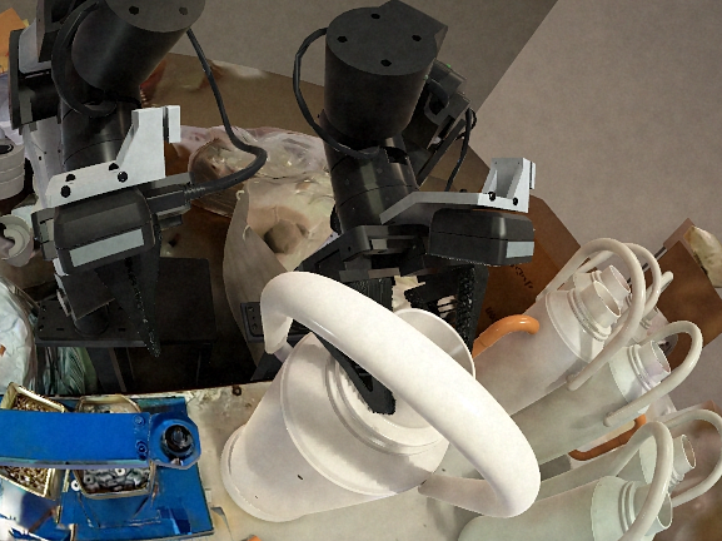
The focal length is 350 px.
[request] Say whether the spot at pixel (x=275, y=318) sits closer to the lens than the spot at pixel (x=544, y=277) does. (Y/N)
[reply] Y.
[request] distance camera the spot at pixel (x=491, y=521)
[reply] That's 45.6 centimeters.
[request] the depth at the spot at pixel (x=378, y=120)?
[reply] Maybe 17.9 centimeters.
[request] Between the spot at pixel (x=183, y=5) and the spot at pixel (x=332, y=132), which is nearer the lens?
[reply] Going with the spot at pixel (x=183, y=5).
